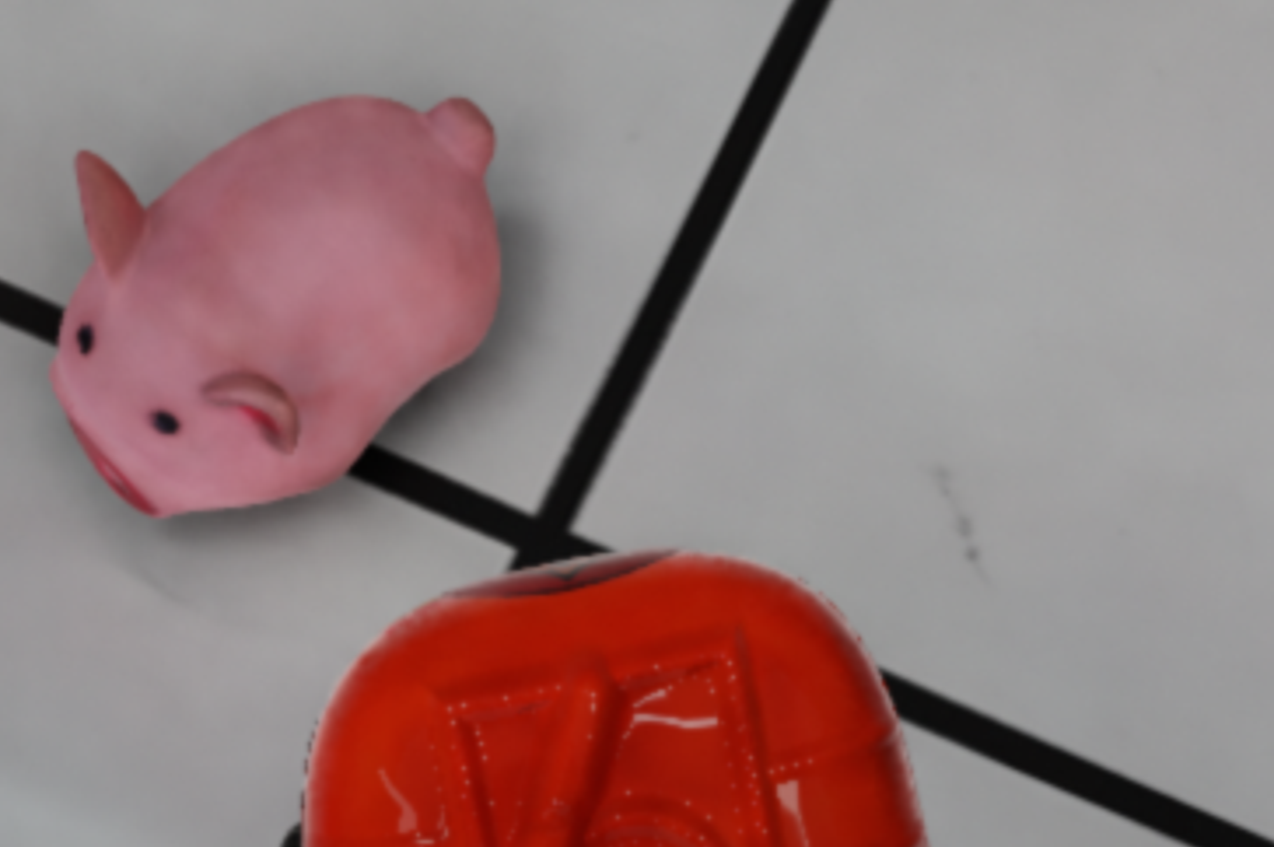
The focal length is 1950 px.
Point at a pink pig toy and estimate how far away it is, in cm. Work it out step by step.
Pixel: (369, 204)
Edge pixels: (59, 351), (500, 256)
Size in the image = sqrt((500 - 59)**2 + (351 - 256)**2) = 451 px
True size ~ 4.2 cm
Distance = focal length * true size / size in the image = 1950 * 4.2 / 451 = 18.2 cm
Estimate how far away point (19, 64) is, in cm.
21.2
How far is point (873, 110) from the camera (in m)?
0.216
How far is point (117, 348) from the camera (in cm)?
18.0
